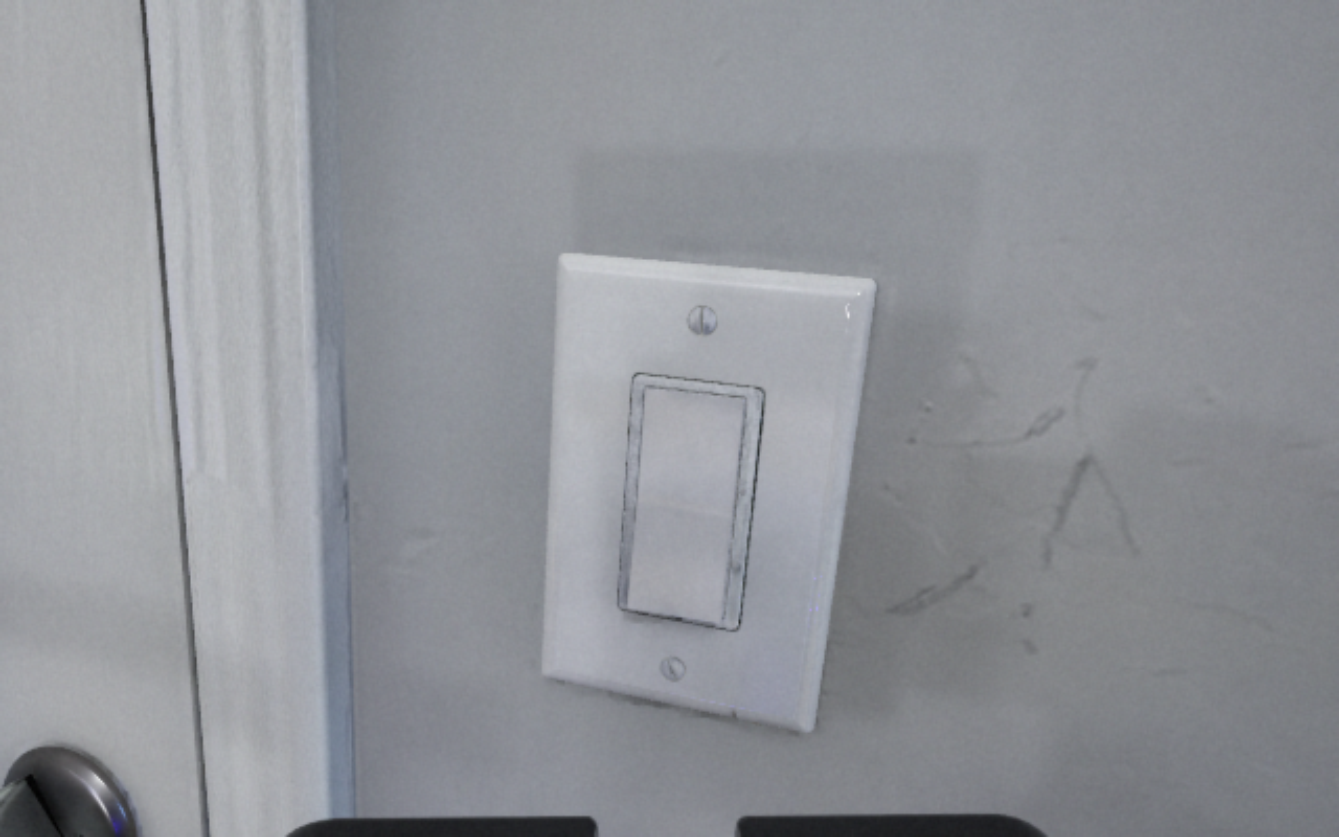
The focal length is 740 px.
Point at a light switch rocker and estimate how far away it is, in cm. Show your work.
Position in the image: (672, 450)
Edge pixels: (672, 614), (696, 391)
Apparent size = √((696 − 672)² + (614 − 391)²) = 224 px
Actual size ≈ 6.0 cm
Depth = focal length × actual size / apparent size = 740 × 6.0 / 224 = 19.8 cm
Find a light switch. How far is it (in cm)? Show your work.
Position in the image: (603, 314)
Edge pixels: (663, 702), (718, 266)
Apparent size = √((718 − 663)² + (702 − 266)²) = 439 px
Actual size ≈ 12.1 cm
Depth = focal length × actual size / apparent size = 740 × 12.1 / 439 = 20.4 cm
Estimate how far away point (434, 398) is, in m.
0.213
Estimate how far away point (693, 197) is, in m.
0.184
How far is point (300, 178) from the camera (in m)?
0.193
